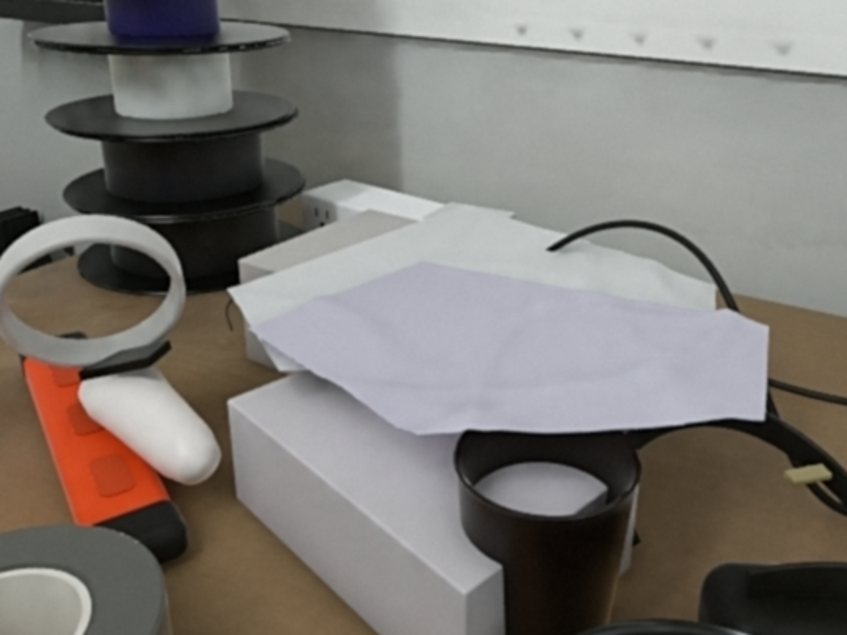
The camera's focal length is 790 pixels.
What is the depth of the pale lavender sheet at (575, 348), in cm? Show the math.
Physical size ≈ 24.9 cm
Endpoints: (278, 348), (767, 348)
Size in the image = 767 − 278 = 489 px
Distance = focal length × physical size ÷ size in the image = 790 × 24.9 ÷ 489 = 40.2 cm
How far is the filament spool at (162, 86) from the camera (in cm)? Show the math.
Physical size ≈ 6.6 cm
Endpoints: (162, 50), (164, 137)
Size in the image = √((164 − 162)² + (137 − 50)²) = 87 px
Distance = focal length × physical size ÷ size in the image = 790 × 6.6 ÷ 87 = 59.9 cm
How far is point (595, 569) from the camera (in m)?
0.299
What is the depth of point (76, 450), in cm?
41.7
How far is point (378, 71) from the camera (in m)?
0.813
